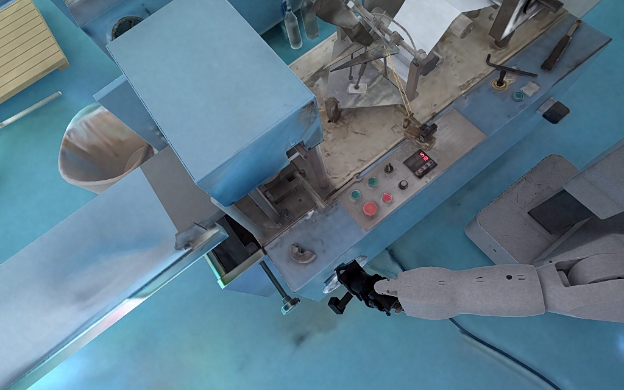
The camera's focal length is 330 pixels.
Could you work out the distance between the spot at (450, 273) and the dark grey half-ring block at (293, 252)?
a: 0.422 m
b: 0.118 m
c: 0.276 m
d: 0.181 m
a
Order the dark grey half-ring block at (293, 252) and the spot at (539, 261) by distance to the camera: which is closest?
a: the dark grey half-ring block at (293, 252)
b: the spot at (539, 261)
a
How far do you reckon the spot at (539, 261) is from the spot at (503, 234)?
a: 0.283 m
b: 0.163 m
b
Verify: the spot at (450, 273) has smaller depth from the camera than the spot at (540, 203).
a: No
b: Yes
b
